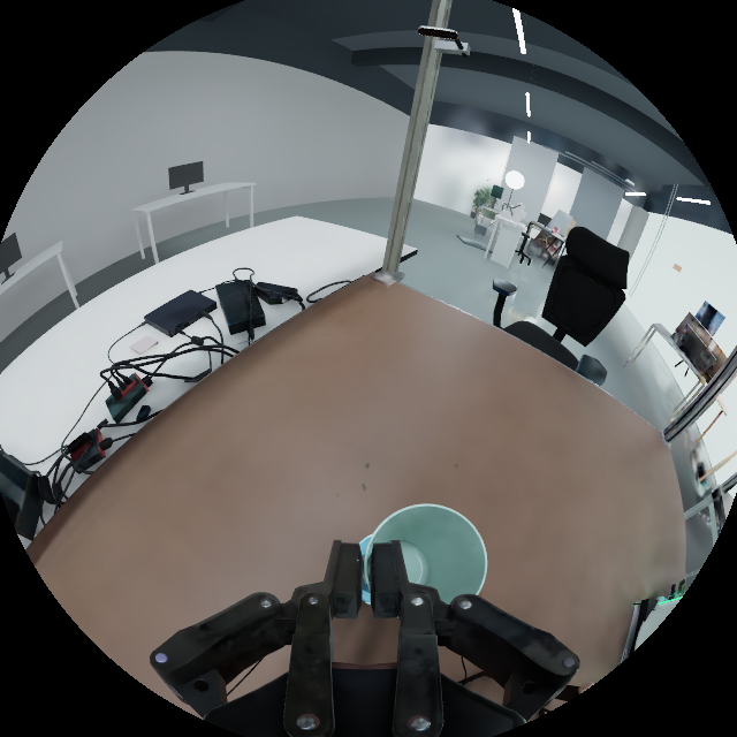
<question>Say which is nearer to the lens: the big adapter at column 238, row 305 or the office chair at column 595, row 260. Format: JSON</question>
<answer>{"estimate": "big adapter"}</answer>
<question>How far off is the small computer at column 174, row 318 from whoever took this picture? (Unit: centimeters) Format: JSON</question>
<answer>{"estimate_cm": 51.4}</answer>
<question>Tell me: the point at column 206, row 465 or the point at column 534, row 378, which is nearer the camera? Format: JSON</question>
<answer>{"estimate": "point at column 206, row 465"}</answer>
